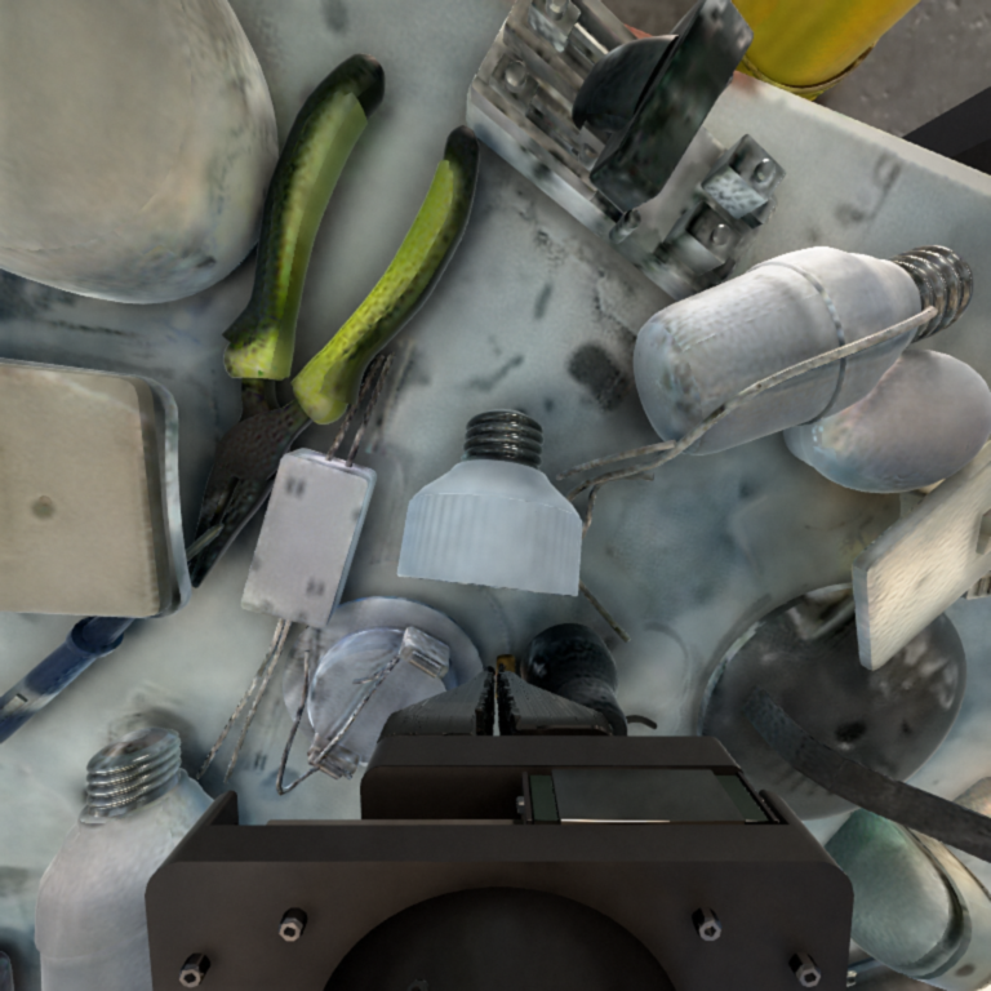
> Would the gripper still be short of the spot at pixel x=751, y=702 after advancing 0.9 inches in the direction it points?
No.
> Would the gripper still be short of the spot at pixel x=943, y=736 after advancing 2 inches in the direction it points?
No.
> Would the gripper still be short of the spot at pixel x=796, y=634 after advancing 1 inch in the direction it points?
No.
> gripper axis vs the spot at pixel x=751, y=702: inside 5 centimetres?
No.
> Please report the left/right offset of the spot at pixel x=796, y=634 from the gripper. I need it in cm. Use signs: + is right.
12
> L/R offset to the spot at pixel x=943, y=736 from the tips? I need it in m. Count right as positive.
0.21
